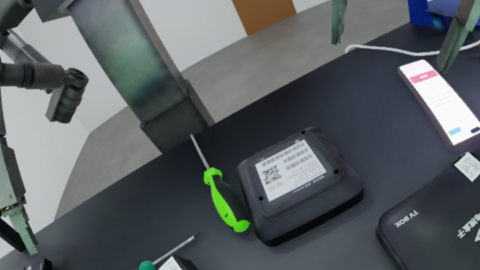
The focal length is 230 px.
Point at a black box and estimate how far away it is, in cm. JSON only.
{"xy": [288, 192], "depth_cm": 20.1}
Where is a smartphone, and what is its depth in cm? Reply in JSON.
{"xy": [456, 119], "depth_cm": 20.9}
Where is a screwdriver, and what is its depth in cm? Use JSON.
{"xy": [224, 203], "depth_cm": 21.9}
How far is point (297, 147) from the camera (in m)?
0.239
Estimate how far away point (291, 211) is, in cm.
18.9
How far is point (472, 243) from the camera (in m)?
0.100
